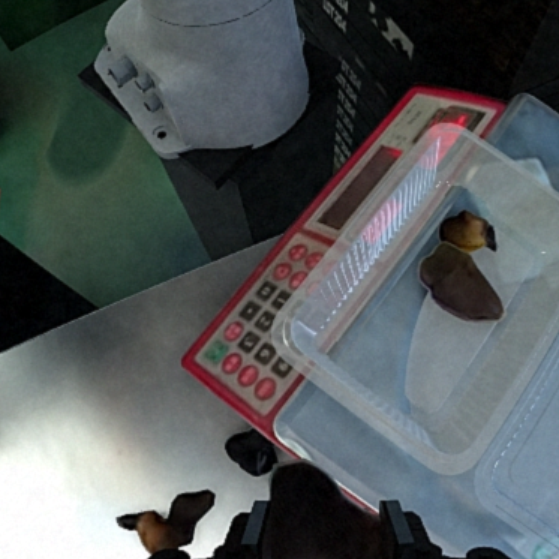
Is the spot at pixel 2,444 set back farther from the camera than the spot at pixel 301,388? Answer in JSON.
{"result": true}

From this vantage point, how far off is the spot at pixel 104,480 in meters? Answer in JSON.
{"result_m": 0.382}

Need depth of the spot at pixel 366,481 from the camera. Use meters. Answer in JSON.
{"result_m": 0.267}

